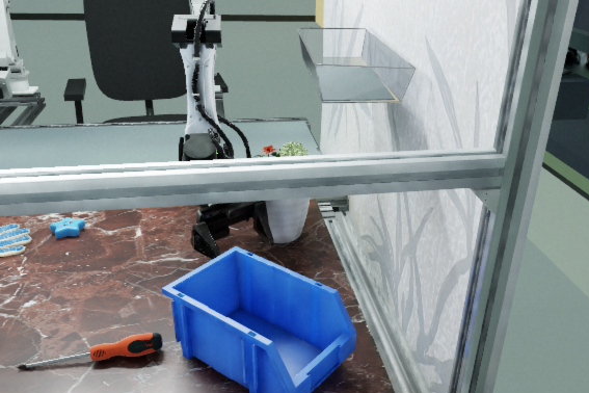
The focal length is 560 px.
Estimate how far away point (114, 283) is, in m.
1.00
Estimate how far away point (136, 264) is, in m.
1.05
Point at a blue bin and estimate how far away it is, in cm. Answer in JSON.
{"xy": [309, 338], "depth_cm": 86.5}
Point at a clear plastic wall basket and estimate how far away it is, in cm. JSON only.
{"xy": [364, 63], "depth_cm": 107.7}
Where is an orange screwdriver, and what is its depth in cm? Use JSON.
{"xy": [97, 352], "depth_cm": 81.6}
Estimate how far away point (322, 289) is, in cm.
81.2
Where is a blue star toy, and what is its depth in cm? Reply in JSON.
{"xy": [67, 224], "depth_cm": 114.1}
